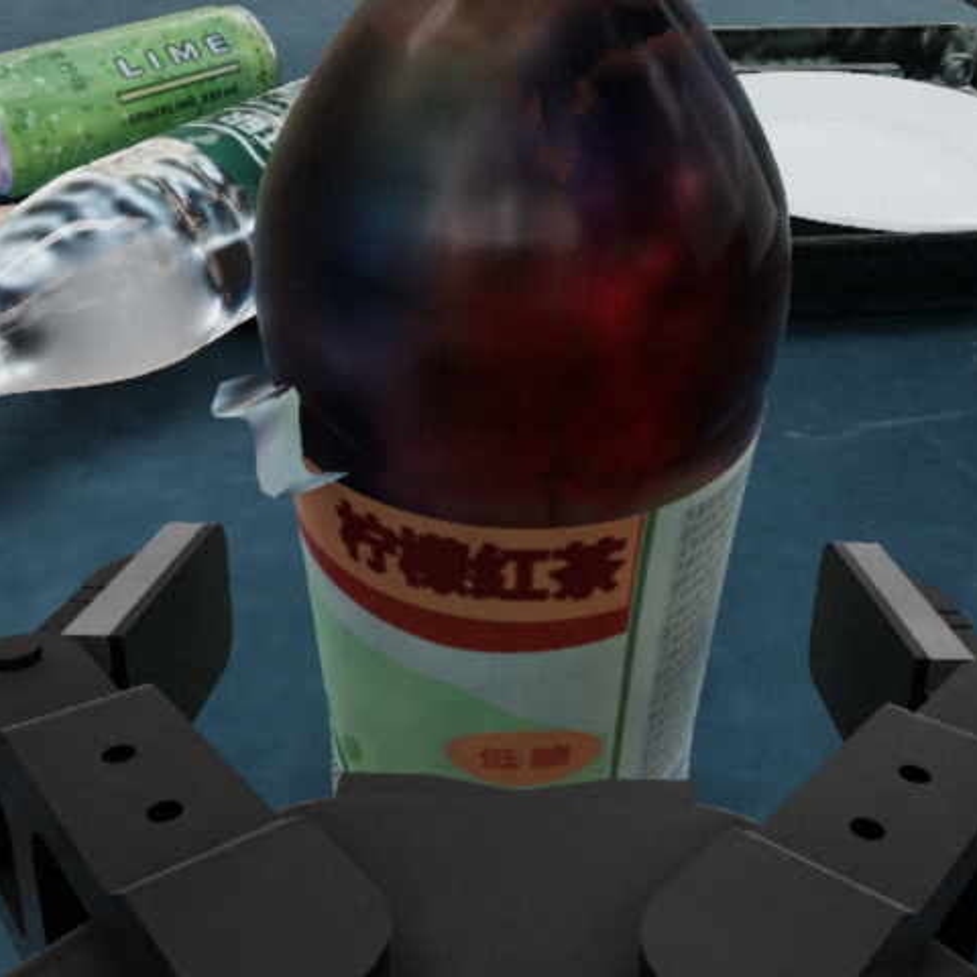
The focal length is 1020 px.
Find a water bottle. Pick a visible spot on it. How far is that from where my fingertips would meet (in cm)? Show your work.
Where the fingertips would meet: pixel (524, 577), depth ≈ 15.4 cm
Water bottle: pixel (129, 296), depth ≈ 29.4 cm
Forward = object depth - fingertip depth = 29.4 - 15.4 = 14.0 cm
Right of the fingertips ≈ -11.8 cm
Down from the fingertips ≈ -6.9 cm
Total distance = sqrt(forward^2 + right^2 + down^2) = sqrt(14.0^2 + (-11.8)^2 + (-6.9)^2) = 19.6 cm
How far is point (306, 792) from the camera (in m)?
0.221
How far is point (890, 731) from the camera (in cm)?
8.5
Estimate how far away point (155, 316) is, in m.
0.301
